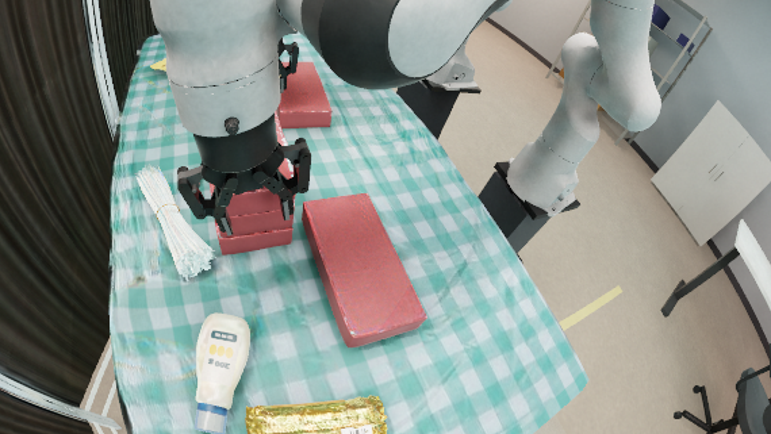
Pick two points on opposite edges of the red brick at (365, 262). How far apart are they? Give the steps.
Real size ≈ 11.9 cm
Endpoints: (320, 278), (396, 252)
Size in pixels = √((396 − 320)² + (278 − 252)²) = 80 px
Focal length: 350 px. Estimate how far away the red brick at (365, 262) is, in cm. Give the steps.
Distance = focal length × real size / size in pixels = 350 × 11.9 / 80 = 52.1 cm
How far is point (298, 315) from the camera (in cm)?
47.3
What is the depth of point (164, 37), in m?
0.168
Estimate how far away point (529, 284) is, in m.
0.619
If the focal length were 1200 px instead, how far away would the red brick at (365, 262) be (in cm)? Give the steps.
Distance = focal length × real size / size in pixels = 1200 × 11.9 / 80 = 178.5 cm
